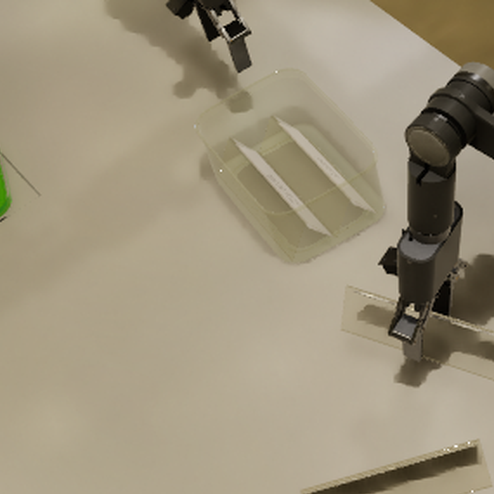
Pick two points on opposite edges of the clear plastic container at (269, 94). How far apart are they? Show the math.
Real span ≈ 18.0 cm
Edge pixels: (232, 199), (357, 128)
Span in the image = √((357 - 232)² + (199 - 128)²) = 144 px
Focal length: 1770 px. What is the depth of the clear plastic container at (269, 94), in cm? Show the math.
Distance from the camera = focal length × real span / span in the image = 1770 × 18.0 / 144 = 221.2 cm
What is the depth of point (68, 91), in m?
2.529
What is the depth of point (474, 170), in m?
2.197
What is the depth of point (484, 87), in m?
1.749
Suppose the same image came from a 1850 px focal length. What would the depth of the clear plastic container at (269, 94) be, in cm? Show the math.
Distance from the camera = focal length × real span / span in the image = 1850 × 18.0 / 144 = 231.2 cm
